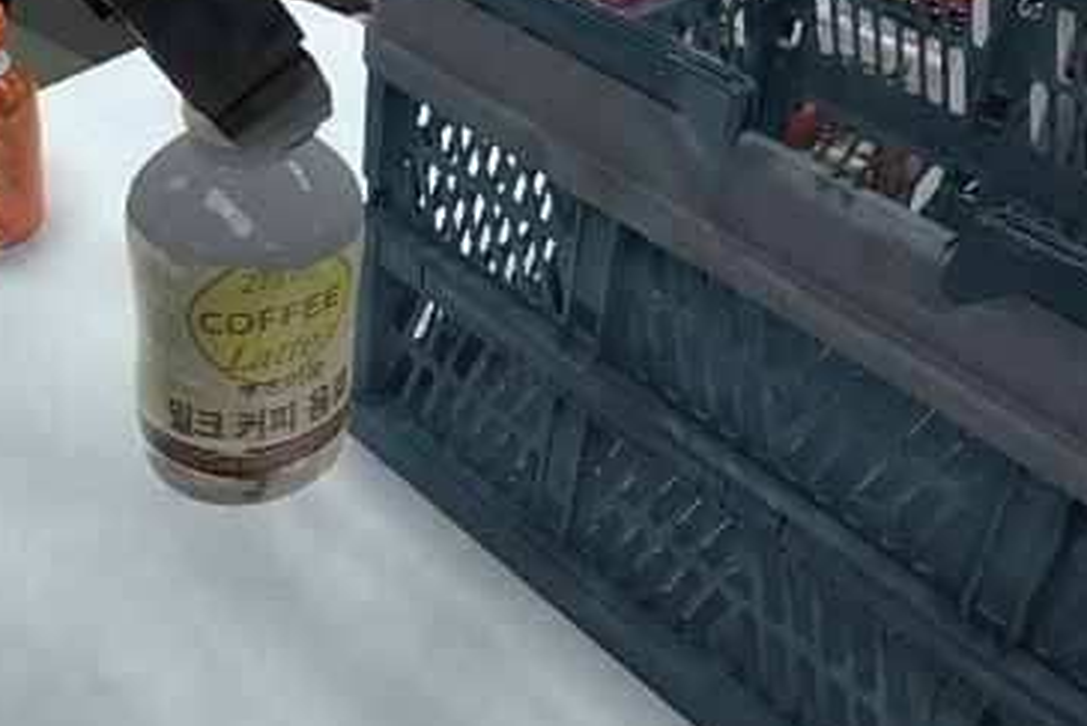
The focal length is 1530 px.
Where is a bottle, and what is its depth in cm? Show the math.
Location: (243, 342)
Opposite edges: (134, 315), (354, 315)
Apparent size = 354 - 134 = 220 px
Physical size ~ 5.8 cm
Distance from the camera = focal length * physical size / apparent size = 1530 * 5.8 / 220 = 40.3 cm
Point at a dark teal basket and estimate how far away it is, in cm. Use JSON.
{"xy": [894, 613], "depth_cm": 49.3}
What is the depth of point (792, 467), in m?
0.701
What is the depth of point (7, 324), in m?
0.764
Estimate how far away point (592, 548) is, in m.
0.652
